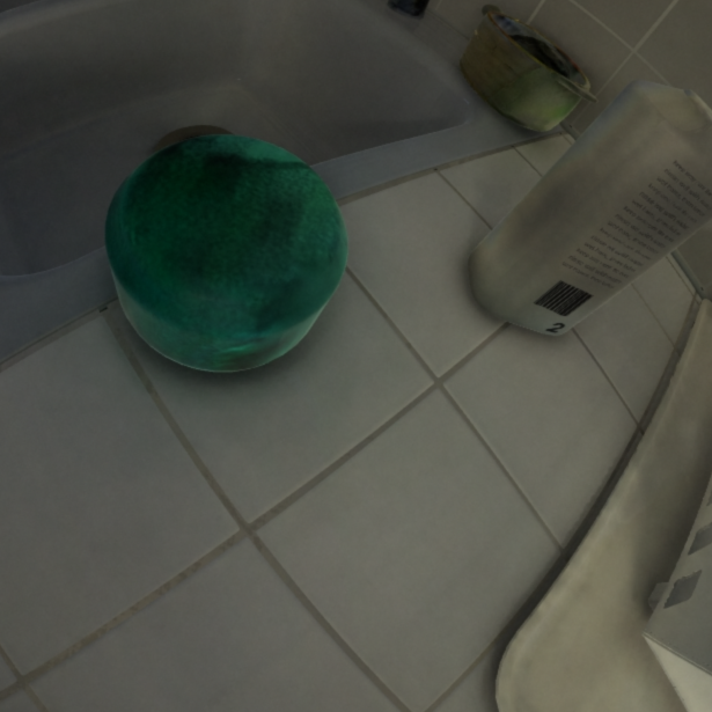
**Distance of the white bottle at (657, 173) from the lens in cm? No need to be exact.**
15 cm.

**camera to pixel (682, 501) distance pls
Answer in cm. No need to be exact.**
24 cm.

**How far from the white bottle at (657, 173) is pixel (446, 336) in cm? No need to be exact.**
13 cm.

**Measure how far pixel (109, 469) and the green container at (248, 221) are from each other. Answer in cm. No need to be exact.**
10 cm.

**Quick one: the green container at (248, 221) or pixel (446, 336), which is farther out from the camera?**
Pixel (446, 336).

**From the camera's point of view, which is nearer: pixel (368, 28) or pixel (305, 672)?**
Pixel (305, 672).

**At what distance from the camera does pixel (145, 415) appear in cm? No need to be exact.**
16 cm.

